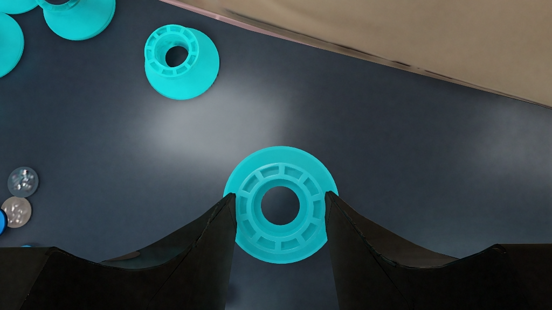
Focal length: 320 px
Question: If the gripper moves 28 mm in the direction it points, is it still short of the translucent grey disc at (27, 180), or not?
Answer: yes

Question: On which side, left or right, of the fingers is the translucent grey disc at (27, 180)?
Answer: left

